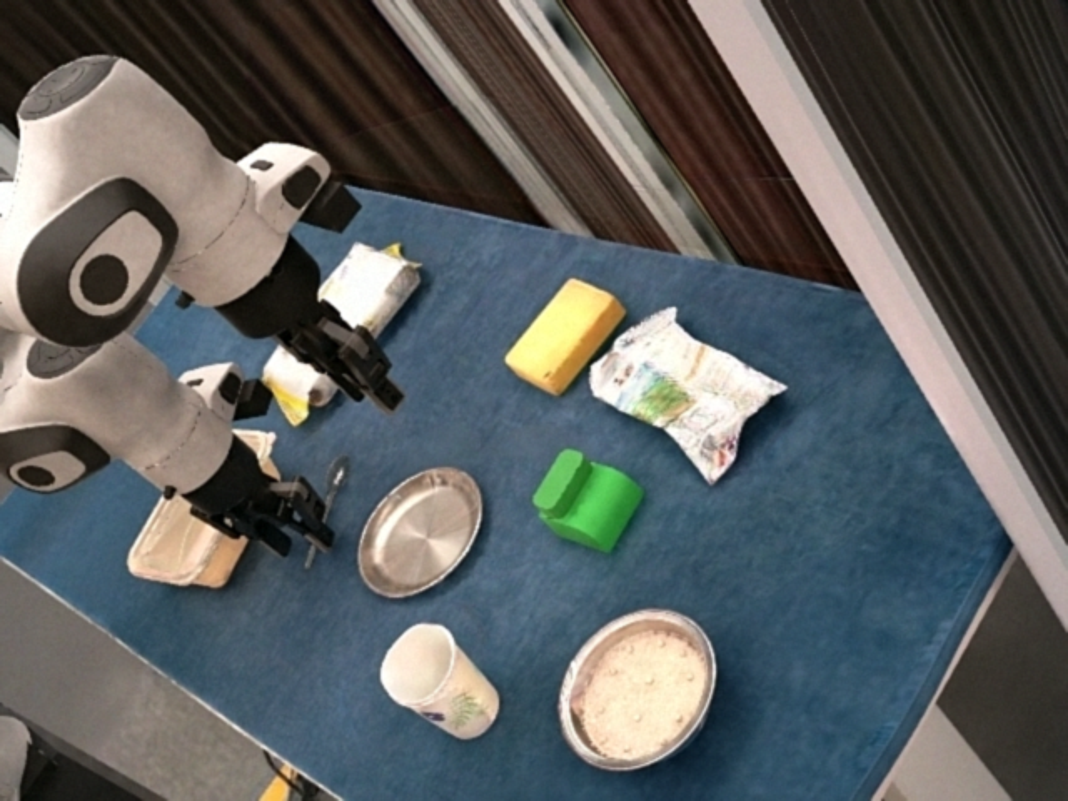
> More than 5 centimetres wide: is that true of the green toy block @ (594,498)? Write 1 for yes and 0 for no.
1
> I want to know how far the white paper cup is from the camera.
The z-distance from the camera to the white paper cup is 129 centimetres.
> How far away from the viewer does the metal bowl sit?
The distance between the camera and the metal bowl comes out to 122 centimetres.
> Can you estimate how long the white paper cup is?
In the real world, the longest dimension of the white paper cup is about 10 centimetres.
> Okay, and how long is the yellow sponge block @ (594,314)?
The real-world length of the yellow sponge block @ (594,314) comes to approximately 11 centimetres.
> Distance between the metal bowl @ (589,681) and the white paper cup @ (411,666) please
The segment joining the metal bowl @ (589,681) and the white paper cup @ (411,666) has a length of 16 centimetres.
